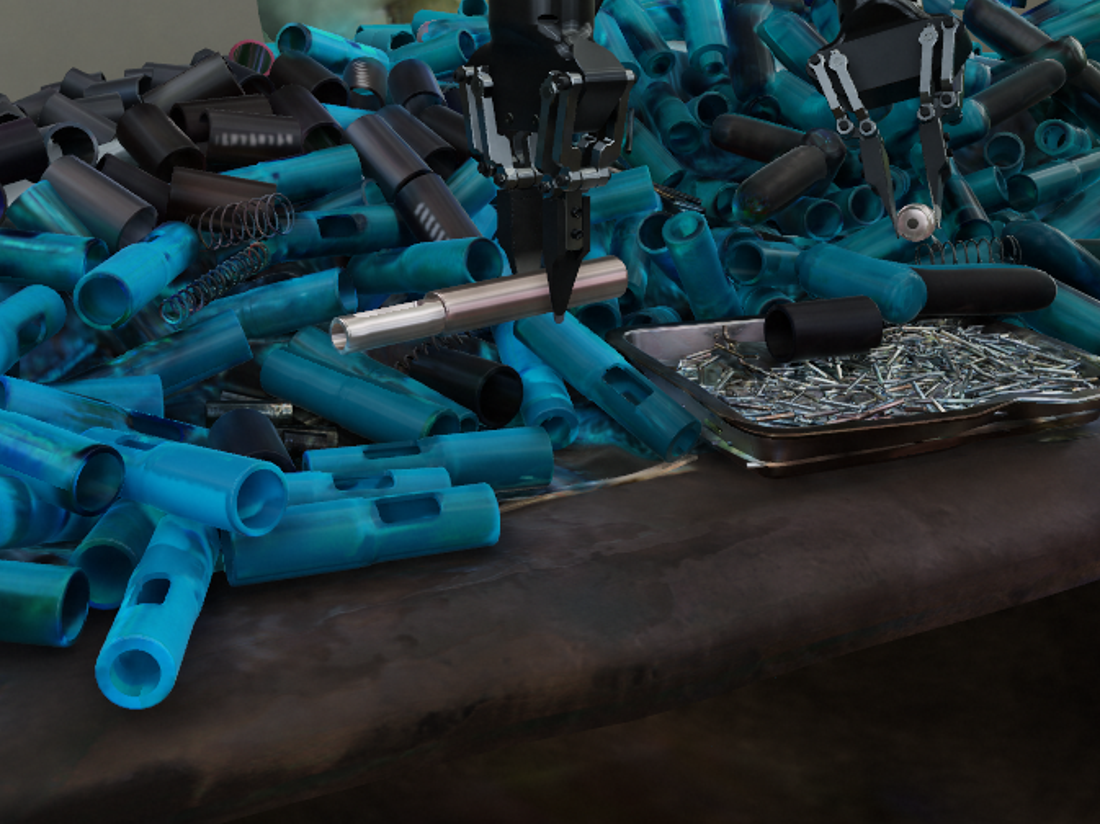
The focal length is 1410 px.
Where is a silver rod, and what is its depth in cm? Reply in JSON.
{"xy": [422, 314], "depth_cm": 62.7}
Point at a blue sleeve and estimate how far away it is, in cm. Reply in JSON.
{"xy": [407, 530], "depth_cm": 59.8}
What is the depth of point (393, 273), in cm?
82.6
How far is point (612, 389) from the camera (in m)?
0.735
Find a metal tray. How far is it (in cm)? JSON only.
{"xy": [734, 432], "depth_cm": 70.2}
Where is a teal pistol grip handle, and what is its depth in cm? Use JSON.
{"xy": [1007, 296], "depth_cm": 86.5}
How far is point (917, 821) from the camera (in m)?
1.460
